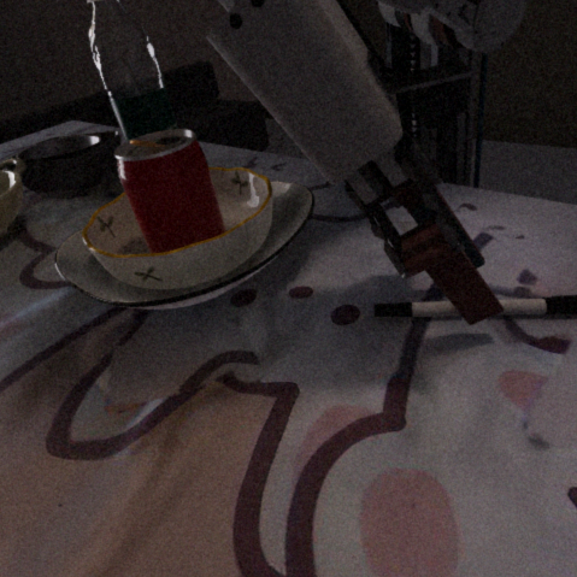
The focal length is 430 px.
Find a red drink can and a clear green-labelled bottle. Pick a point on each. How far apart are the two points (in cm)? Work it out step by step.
Red drink can: pixel (152, 165), depth ≈ 29.6 cm
Clear green-labelled bottle: pixel (111, 30), depth ≈ 41.9 cm
Difference across the image ≈ 17.7 cm
Depth difference = 41.9 − 29.6 = 12.3 cm
Straight-line distance = √(difference across the image² + depth difference²) = √(17.7² + 12.3²) = 21.6 cm
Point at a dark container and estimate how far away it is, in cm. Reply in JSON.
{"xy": [57, 182], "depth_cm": 56.6}
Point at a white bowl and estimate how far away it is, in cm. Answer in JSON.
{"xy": [241, 211], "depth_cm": 39.3}
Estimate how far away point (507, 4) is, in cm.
36.1
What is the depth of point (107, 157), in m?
0.581
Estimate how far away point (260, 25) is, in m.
0.162
